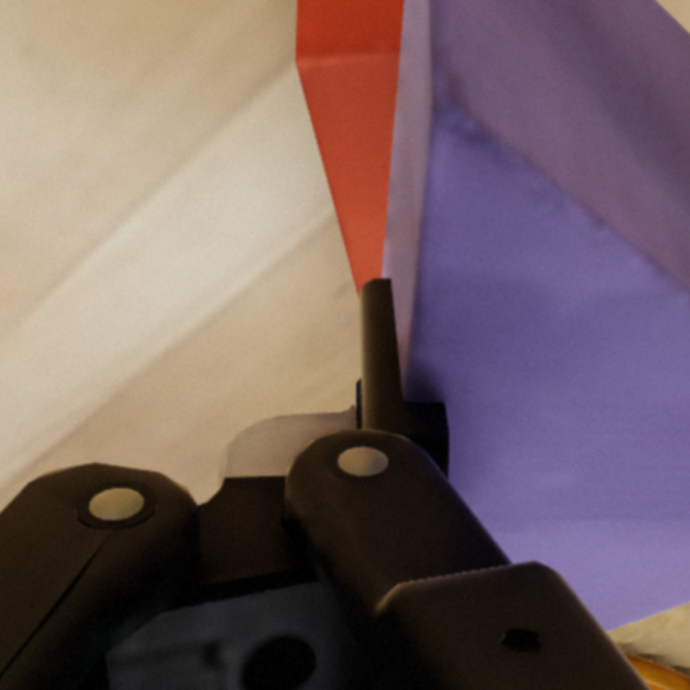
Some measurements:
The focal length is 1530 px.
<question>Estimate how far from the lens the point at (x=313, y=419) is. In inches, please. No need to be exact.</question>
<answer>Roughly 5 inches from the viewpoint.</answer>
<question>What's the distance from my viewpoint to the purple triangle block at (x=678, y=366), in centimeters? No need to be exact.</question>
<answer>Somewhere near 13 centimeters.</answer>
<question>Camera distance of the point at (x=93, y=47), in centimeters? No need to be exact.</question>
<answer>Its depth is about 24 centimeters.</answer>
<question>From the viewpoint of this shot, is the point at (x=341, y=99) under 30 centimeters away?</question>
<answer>yep</answer>
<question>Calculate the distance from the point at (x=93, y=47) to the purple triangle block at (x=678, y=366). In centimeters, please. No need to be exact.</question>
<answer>~14 centimeters</answer>
